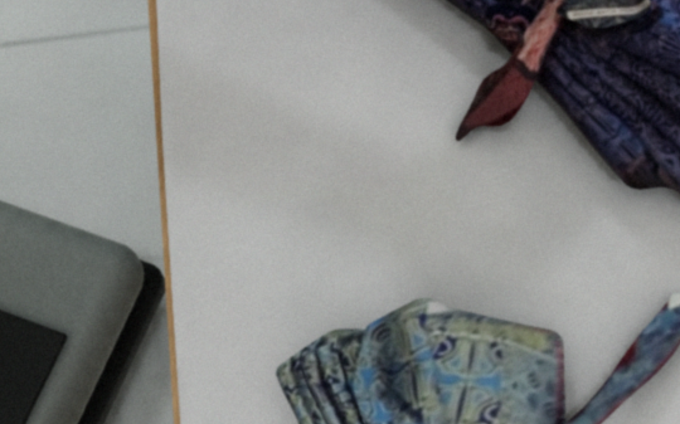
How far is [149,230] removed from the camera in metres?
1.53

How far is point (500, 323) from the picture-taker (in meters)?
0.61

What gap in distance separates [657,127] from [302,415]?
271 millimetres

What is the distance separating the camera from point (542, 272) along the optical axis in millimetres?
664

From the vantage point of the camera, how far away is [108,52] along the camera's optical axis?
164.5cm

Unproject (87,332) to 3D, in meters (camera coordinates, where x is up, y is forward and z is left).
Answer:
(-0.145, 1.271, 0.301)

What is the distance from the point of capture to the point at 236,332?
654mm

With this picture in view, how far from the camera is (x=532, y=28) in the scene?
652 millimetres

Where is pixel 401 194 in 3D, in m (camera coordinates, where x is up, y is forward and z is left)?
(0.011, 0.686, -0.040)

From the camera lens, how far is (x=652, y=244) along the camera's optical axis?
0.67m

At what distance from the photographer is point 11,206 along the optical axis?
1347mm

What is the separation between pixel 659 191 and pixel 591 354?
120 mm

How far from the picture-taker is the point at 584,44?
64.6 centimetres

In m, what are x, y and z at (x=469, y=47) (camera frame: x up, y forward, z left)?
(0.113, 0.727, -0.089)
